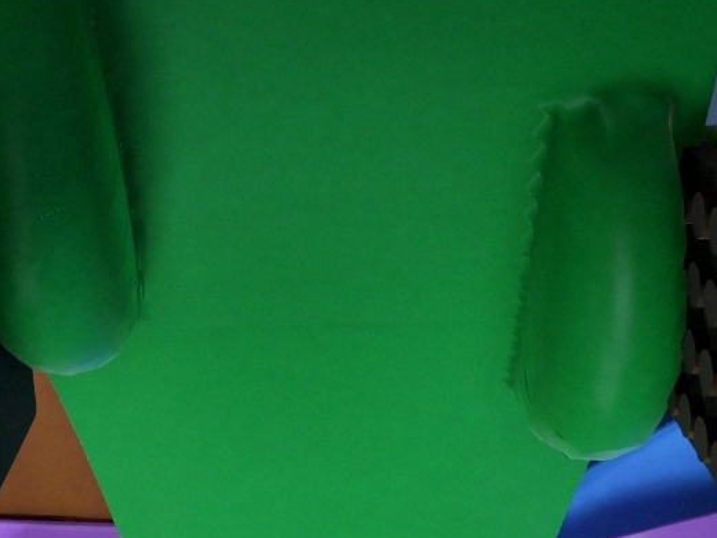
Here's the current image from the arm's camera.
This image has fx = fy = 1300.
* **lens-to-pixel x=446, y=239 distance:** 0.100m
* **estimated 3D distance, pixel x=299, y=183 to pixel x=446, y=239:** 0.013m
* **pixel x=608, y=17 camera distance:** 0.087m
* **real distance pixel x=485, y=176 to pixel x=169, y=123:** 0.023m
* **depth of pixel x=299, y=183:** 0.096m
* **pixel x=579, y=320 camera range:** 0.090m
